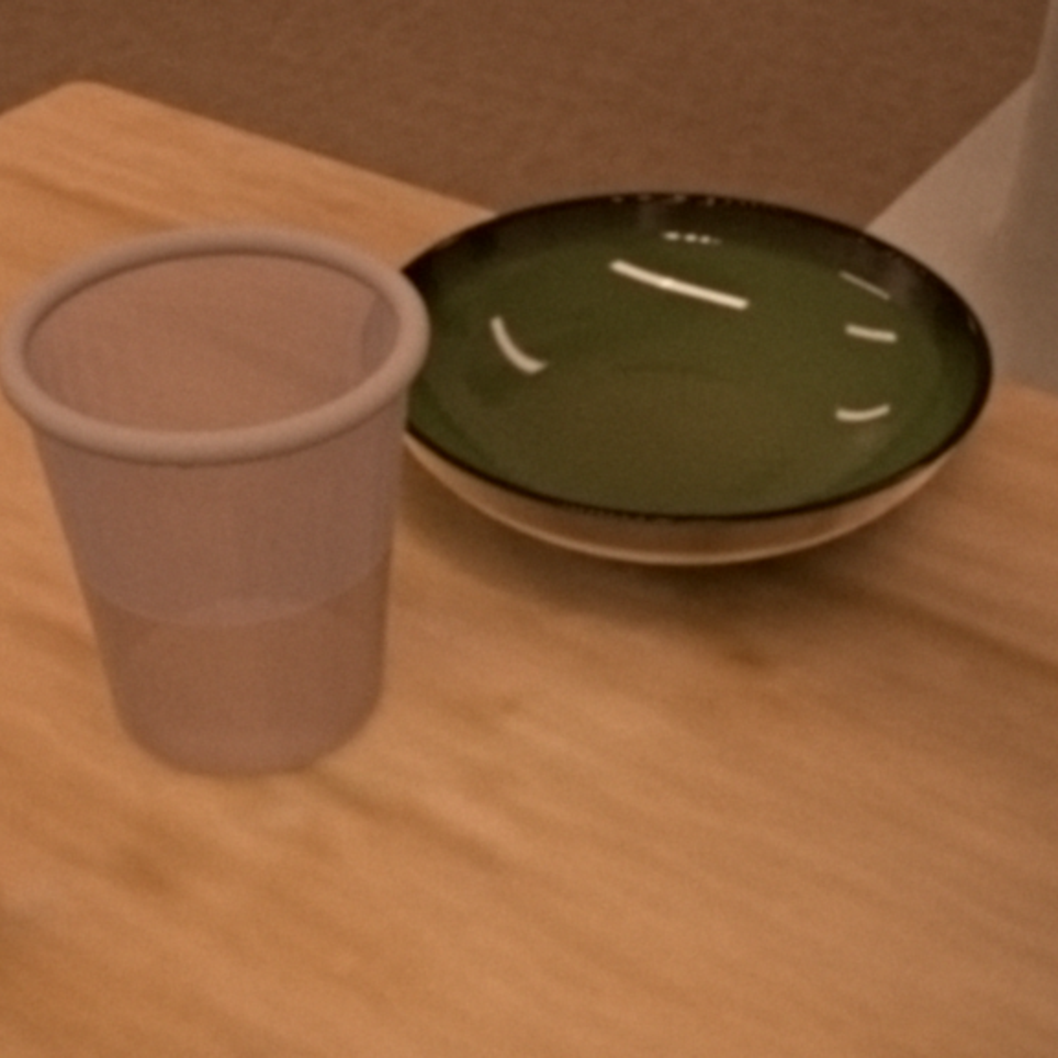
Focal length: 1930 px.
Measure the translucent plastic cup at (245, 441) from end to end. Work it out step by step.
True size ≈ 14.4 cm
Opposite edges: (170, 231), (351, 738)
Size in pixels = √((351 - 170)² + (738 - 231)²) = 538 px
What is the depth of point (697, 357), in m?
0.673
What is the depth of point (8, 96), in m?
1.918
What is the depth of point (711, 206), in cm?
68.8
